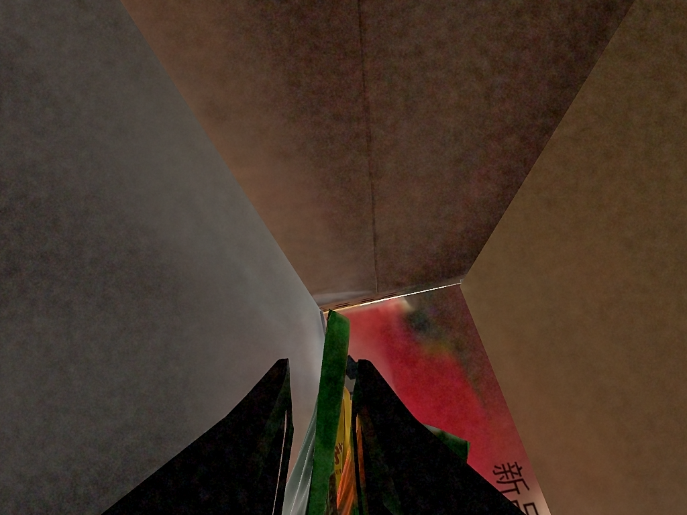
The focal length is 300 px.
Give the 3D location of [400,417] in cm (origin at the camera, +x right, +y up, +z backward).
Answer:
(1.2, -3.4, -6.4)

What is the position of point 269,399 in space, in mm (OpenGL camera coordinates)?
(-17, -33, -70)

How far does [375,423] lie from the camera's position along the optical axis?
0.061m

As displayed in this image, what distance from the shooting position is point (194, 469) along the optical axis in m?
0.047

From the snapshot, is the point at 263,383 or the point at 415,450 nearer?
the point at 415,450

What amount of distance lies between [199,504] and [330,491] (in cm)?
8.2

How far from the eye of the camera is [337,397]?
8.9 cm

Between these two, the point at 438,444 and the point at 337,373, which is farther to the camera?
the point at 337,373

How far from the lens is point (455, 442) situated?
0.280 feet

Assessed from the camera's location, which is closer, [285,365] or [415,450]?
[415,450]

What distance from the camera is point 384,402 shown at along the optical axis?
7.1cm

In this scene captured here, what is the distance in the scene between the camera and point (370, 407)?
0.068 metres

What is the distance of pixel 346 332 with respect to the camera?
0.093 metres

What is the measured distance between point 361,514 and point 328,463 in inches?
0.58

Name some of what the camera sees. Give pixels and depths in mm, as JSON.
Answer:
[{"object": "green bag", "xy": [316, 450], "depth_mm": 75}]

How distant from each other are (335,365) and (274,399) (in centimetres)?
2.2

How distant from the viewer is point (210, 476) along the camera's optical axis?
46 millimetres
